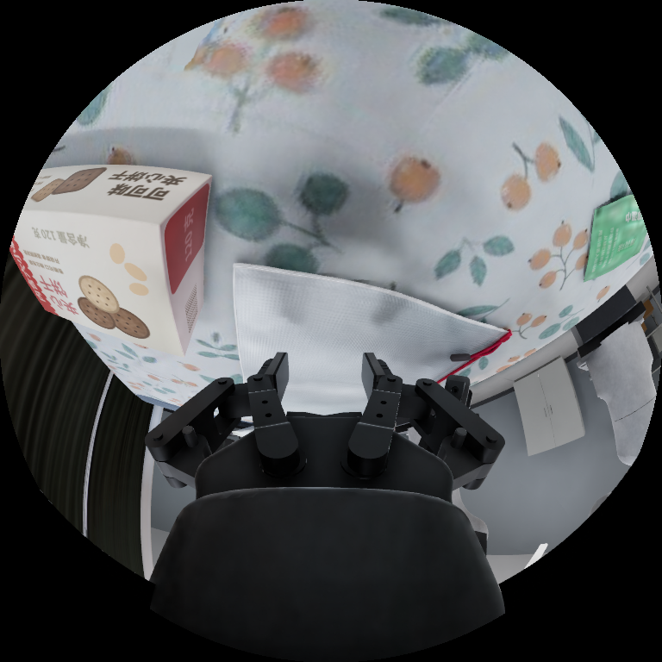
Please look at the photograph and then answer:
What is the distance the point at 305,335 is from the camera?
0.184m

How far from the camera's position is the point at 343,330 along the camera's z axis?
0.578 ft

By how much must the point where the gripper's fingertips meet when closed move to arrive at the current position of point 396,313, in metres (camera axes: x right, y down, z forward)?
(0.050, -0.038, 0.003)

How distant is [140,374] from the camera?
0.293 meters

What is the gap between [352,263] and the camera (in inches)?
4.96

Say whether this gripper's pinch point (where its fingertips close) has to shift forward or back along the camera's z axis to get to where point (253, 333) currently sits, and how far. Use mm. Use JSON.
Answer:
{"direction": "forward", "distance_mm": 23}

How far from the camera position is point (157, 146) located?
58mm

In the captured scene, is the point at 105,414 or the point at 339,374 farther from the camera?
the point at 105,414

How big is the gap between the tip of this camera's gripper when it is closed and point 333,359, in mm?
61

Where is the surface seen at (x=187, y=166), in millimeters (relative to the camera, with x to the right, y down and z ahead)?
(-66, -75, 71)

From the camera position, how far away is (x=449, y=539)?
2.1 centimetres

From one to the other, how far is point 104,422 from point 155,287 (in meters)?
0.751

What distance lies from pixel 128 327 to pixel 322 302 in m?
0.126

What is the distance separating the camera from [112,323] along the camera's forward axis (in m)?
0.093

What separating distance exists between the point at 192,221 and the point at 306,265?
0.222 feet

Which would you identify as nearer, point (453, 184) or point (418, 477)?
point (418, 477)

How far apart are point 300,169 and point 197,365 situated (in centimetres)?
24.7

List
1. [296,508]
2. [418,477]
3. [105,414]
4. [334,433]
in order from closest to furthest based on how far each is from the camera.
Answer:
[296,508] < [418,477] < [334,433] < [105,414]

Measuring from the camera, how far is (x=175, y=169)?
0.226 ft

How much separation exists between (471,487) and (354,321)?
13.0 cm

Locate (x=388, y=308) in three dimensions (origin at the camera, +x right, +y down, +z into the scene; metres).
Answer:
(0.040, -0.016, 0.154)

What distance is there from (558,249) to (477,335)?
0.350 ft

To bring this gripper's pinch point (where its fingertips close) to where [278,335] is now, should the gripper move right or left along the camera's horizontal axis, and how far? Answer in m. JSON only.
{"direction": "left", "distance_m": 0.038}

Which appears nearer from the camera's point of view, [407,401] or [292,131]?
[292,131]

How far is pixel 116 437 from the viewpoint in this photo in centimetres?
46.5

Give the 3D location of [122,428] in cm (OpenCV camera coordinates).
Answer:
(-72.8, 34.2, 51.1)

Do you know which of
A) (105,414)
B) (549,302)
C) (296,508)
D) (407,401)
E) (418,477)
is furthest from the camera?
(105,414)
